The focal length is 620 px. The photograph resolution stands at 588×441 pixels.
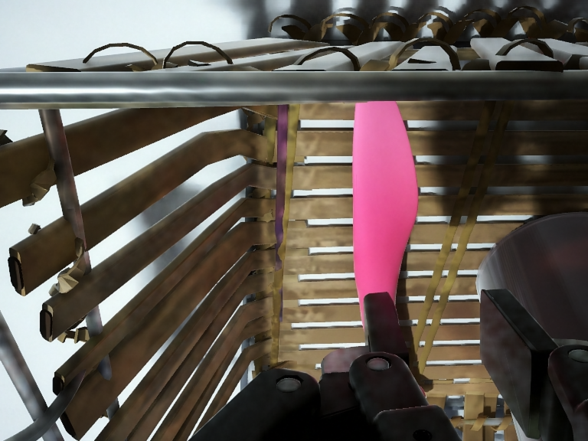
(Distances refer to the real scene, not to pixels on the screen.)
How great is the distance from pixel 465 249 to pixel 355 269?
43 millimetres

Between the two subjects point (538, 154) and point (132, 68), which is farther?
point (538, 154)

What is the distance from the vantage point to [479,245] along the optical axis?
0.237 metres

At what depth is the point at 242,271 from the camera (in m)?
0.224

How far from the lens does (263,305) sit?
0.831 ft

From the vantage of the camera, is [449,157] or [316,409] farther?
[449,157]

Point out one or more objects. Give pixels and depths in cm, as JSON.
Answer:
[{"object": "pink utensil", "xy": [398, 204], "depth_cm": 21.3}, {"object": "brown basket", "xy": [161, 79], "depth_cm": 8.1}]

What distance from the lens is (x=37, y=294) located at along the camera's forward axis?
0.829ft

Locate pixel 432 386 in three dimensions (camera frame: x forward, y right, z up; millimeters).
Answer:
(297, 67, -80)

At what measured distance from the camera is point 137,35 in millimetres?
179

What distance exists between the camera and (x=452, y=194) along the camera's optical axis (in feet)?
0.722

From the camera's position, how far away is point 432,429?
95 millimetres

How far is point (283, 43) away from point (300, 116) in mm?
44

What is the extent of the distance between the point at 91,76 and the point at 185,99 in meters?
0.013

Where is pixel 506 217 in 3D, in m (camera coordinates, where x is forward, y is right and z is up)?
(0.228, 0.079, 0.001)

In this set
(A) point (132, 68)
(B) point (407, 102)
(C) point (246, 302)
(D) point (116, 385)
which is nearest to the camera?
(A) point (132, 68)

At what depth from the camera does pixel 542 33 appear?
173mm

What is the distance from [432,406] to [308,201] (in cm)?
12.5
